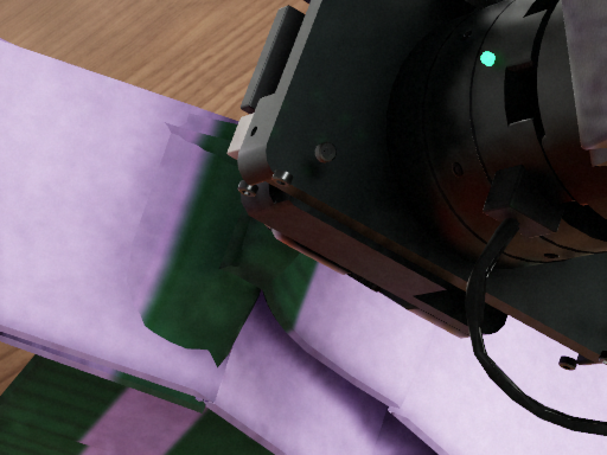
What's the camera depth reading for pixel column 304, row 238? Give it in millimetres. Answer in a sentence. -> Pixel column 304, row 238 has a depth from the camera of 492mm.
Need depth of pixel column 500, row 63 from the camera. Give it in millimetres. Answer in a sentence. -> In this image, the depth of pixel column 500, row 63 is roughly 444mm.
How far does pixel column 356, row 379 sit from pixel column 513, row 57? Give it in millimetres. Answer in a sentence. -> As the crow flies, pixel column 513, row 57 to pixel column 356, row 379 is 193mm.
